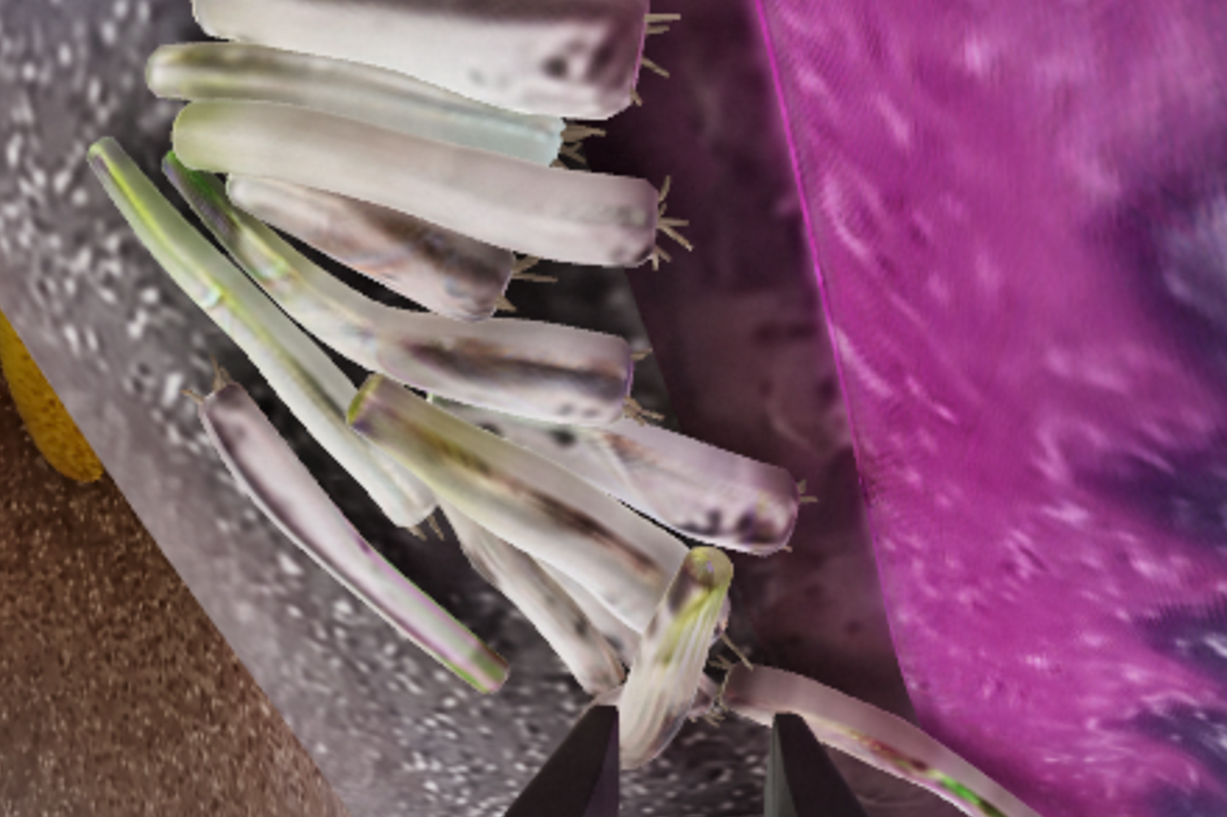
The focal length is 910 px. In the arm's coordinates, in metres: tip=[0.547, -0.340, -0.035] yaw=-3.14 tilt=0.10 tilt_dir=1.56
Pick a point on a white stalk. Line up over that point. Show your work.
White stalk: at (681, 662)
Where the gripper would land: (699, 645)
Gap right in the image ≈ -0.002 m
Gap up in the image ≈ -0.003 m
Image right, in the arm's axes = (cos(yaw), sin(yaw)) = (cos(-3.14), sin(-3.14)) = (-1.000, -0.002)
Image up, in the arm's axes = (-sin(yaw), cos(yaw)) = (0.002, -1.000)
Move = gap right × image right + gap up × image up = -0.002 × (-1.000, -0.002) + (-0.003) × (0.002, -1.000) = (0.002, 0.003) m
Target = tip + move = (0.547, -0.340) + (0.002, 0.003) = (0.549, -0.337) m
Length of the move = √(0.002² + 0.003²) = 0.004 m
Lined up before moving (within 0.02 m)? 0.004 < 0.02, so yes
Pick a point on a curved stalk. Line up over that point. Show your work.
Curved stalk: at (478, 358)
Where the gripper would land: (699, 645)
Gap right in the image ≈ -0.030 m
Gap up in the image ≈ 0.035 m
Image right, in the arm's axes = (cos(yaw), sin(yaw)) = (cos(-3.14), sin(-3.14)) = (-1.000, -0.002)
Image up, in the arm's axes = (-sin(yaw), cos(yaw)) = (0.002, -1.000)
Move = gap right × image right + gap up × image up = -0.030 × (-1.000, -0.002) + 0.035 × (0.002, -1.000) = (0.030, -0.035) m
Target = tip + move = (0.547, -0.340) + (0.030, -0.035) = (0.577, -0.375) m
Length of the move = √(0.030² + (-0.035)²) = 0.046 m
Lined up before moving (within 0.02 m)? 0.046 ≥ 0.02, so no
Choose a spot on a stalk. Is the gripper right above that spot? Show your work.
Stalk: at (598, 218)
Where the gripper would land: (699, 645)
Gap right in the image ≈ -0.014 m
Gap up in the image ≈ 0.055 m
Image right, in the arm's axes = (cos(yaw), sin(yaw)) = (cos(-3.14), sin(-3.14)) = (-1.000, -0.002)
Image up, in the arm's axes = (-sin(yaw), cos(yaw)) = (0.002, -1.000)
Move = gap right × image right + gap up × image up = -0.014 × (-1.000, -0.002) + 0.055 × (0.002, -1.000) = (0.014, -0.055) m
Target = tip + move = (0.547, -0.340) + (0.014, -0.055) = (0.561, -0.395) m
Length of the move = √(0.014² + (-0.055)²) = 0.057 m
Lined up (within 0.02 m)? 0.057 ≥ 0.02, so no
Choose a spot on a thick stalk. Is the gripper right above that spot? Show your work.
Thick stalk: at (439, 1)
Where the gripper would land: (699, 645)
Gap right in the image ≈ -0.031 m
Gap up in the image ≈ 0.080 m
Image right, in the arm's axes = (cos(yaw), sin(yaw)) = (cos(-3.14), sin(-3.14)) = (-1.000, -0.002)
Image up, in the arm's axes = (-sin(yaw), cos(yaw)) = (0.002, -1.000)
Move = gap right × image right + gap up × image up = -0.031 × (-1.000, -0.002) + 0.080 × (0.002, -1.000) = (0.031, -0.080) m
Target = tip + move = (0.547, -0.340) + (0.031, -0.080) = (0.578, -0.420) m
Length of the move = √(0.031² + (-0.080)²) = 0.086 m
Lined up (within 0.02 m)? 0.086 ≥ 0.02, so no
